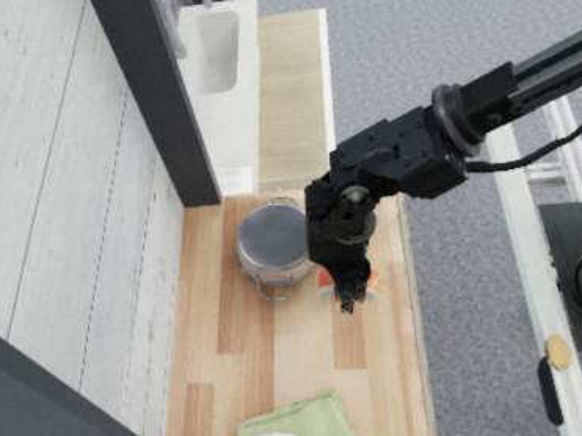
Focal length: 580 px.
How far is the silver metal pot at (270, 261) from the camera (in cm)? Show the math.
Real size ≈ 9.5 cm
Edge pixels: (252, 210), (300, 280)
Apparent size = sqrt((300 - 252)^2 + (280 - 210)^2) = 85 px
Distance = focal length * real size / apparent size = 580 * 9.5 / 85 = 64.8 cm
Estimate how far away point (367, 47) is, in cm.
161.2
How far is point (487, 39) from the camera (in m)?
1.537
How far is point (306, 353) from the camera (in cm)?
58.9
